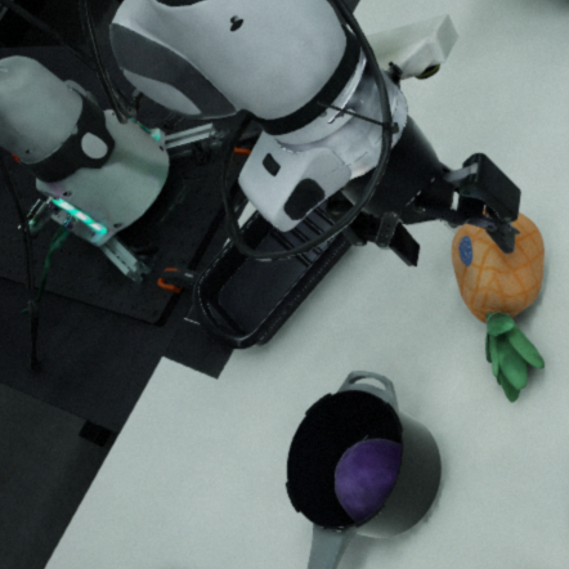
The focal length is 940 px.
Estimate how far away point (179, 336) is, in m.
1.095
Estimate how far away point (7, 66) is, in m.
1.117
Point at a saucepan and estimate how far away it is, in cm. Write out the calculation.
Pixel: (373, 421)
Edge pixels: (291, 444), (384, 538)
Apparent size = √((384 - 291)² + (538 - 444)²) = 132 px
Actual size ≈ 11.0 cm
Depth = focal length × actual size / apparent size = 940 × 11.0 / 132 = 78.3 cm
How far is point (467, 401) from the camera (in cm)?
83.8
